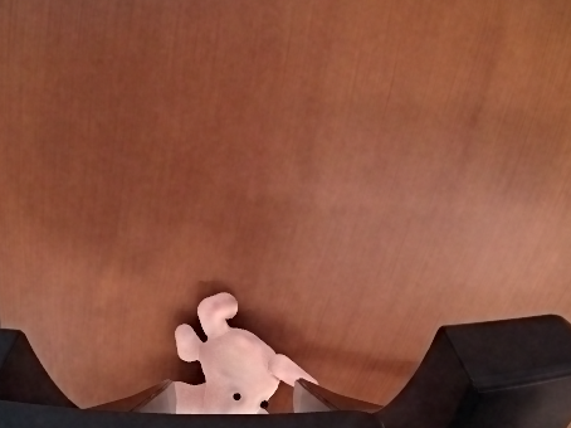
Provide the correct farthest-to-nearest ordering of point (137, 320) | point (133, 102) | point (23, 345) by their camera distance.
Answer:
point (137, 320) > point (133, 102) > point (23, 345)

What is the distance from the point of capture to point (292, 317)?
195 mm

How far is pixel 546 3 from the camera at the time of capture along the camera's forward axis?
0.471 feet

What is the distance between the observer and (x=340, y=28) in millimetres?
149

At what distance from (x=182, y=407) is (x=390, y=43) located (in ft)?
0.526

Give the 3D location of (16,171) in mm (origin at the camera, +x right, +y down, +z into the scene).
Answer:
(-103, -16, 167)

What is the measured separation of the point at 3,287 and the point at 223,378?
0.349ft

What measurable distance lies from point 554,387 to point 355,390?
0.575 feet

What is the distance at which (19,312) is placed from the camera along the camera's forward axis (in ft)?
0.639

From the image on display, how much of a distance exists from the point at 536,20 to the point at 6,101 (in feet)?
0.631

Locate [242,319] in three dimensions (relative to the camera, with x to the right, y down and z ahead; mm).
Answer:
(-17, 43, 195)

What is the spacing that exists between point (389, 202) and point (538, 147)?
2.43 inches

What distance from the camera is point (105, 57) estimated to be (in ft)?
0.494

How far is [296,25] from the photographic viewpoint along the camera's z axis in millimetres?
148

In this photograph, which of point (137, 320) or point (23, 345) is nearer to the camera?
point (23, 345)

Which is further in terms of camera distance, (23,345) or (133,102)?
(133,102)

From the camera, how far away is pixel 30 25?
144mm

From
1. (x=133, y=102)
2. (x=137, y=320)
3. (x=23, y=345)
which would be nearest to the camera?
(x=23, y=345)

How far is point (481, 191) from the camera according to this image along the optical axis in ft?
0.567

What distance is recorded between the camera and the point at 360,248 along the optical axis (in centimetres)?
18.2

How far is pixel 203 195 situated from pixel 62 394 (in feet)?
0.381

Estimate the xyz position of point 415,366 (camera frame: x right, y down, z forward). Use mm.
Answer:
(59, 68, 207)
